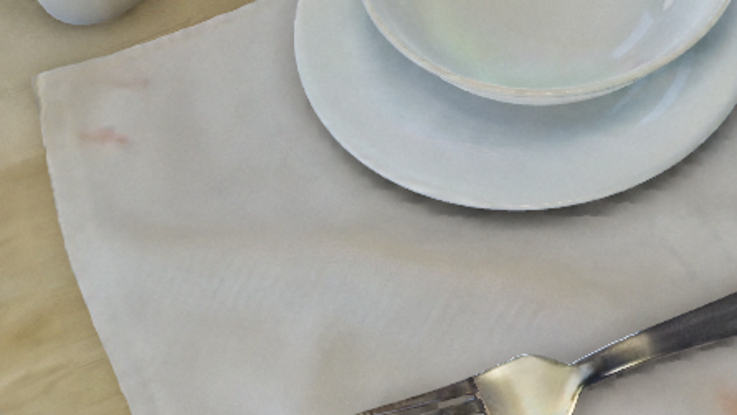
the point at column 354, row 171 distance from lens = 42 centimeters
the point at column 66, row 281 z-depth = 42 centimeters
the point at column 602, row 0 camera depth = 44 centimeters
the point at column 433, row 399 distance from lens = 37 centimeters
